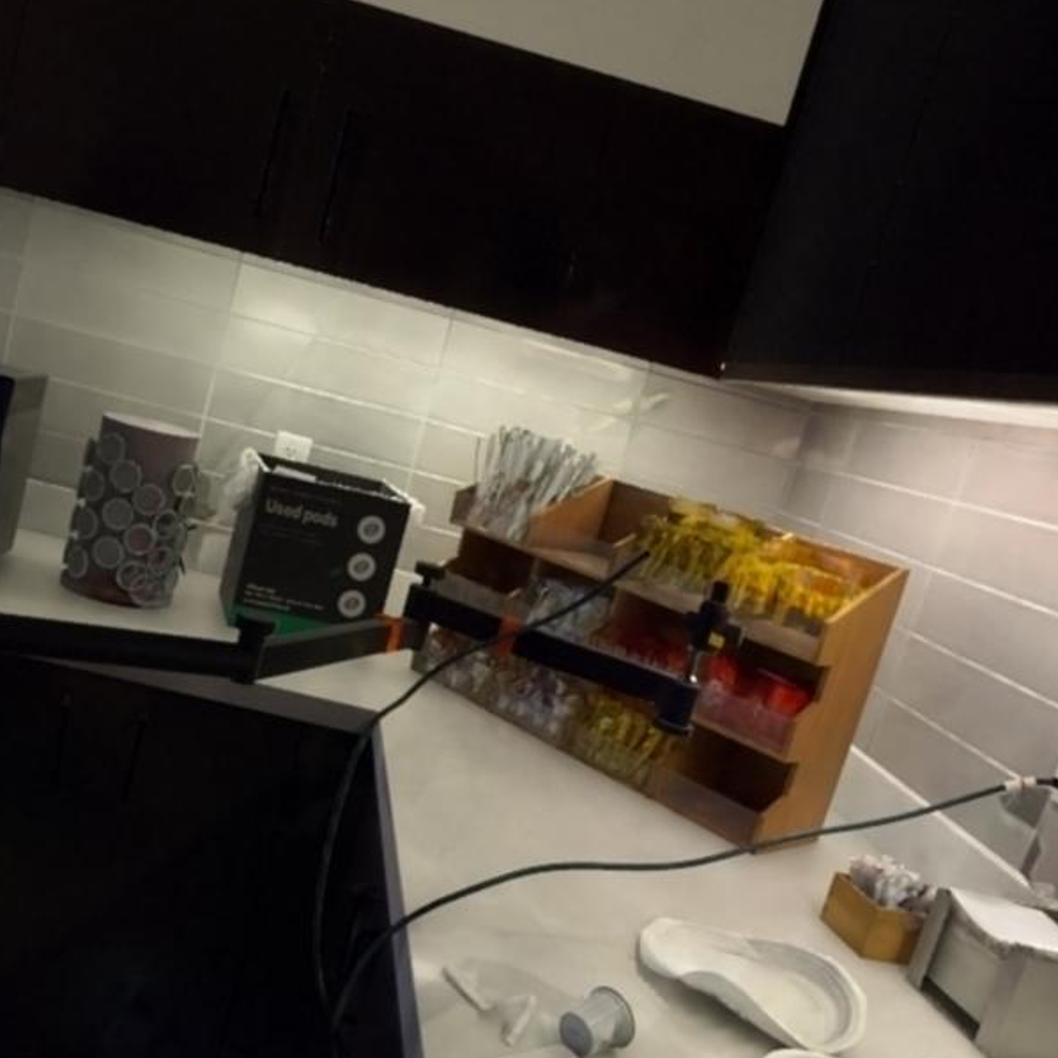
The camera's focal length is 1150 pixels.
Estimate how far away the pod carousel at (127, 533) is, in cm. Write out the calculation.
Actual size: about 30.6 cm
Opposite edges: (112, 604), (152, 421)
Size in the image = sqrt((152 - 112)^2 + (604 - 421)^2) = 187 px
Depth = focal length * actual size / size in the image = 1150 * 30.6 / 187 = 188.2 cm
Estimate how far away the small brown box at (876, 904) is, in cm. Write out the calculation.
Actual size: about 11.2 cm
Opposite edges: (858, 957), (891, 865)
Size in the image = sqrt((891 - 858)^2 + (957 - 865)^2) = 98 px
Depth = focal length * actual size / size in the image = 1150 * 11.2 / 98 = 131.4 cm
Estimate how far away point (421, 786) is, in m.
1.427
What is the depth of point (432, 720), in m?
1.707
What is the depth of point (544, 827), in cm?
139.9
